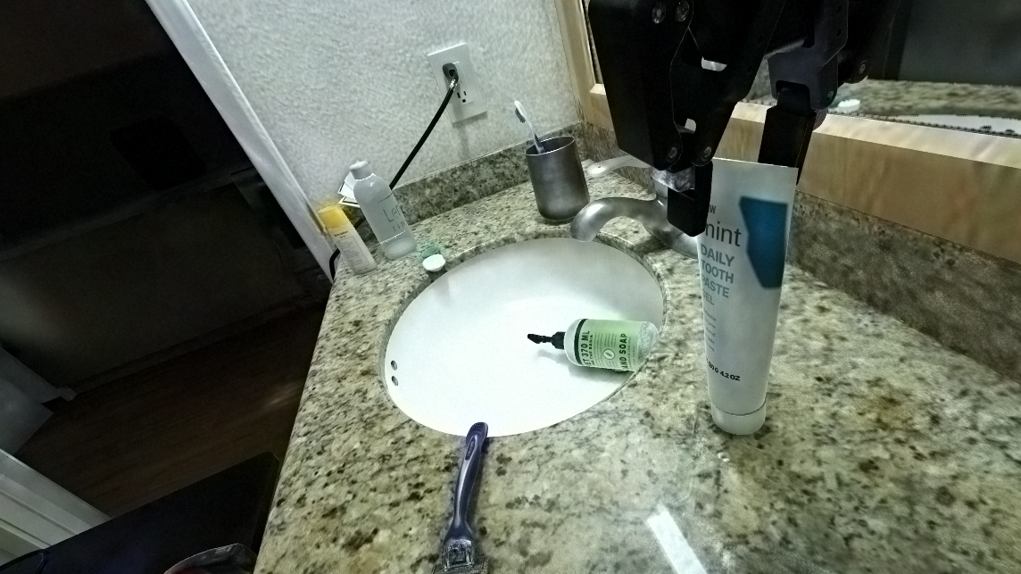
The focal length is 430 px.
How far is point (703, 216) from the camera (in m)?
0.201
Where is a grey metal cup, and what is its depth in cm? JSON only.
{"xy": [550, 172], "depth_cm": 63.7}
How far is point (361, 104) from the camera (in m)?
0.767
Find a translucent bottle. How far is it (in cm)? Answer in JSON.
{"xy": [378, 194], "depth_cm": 68.3}
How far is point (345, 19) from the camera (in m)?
0.702
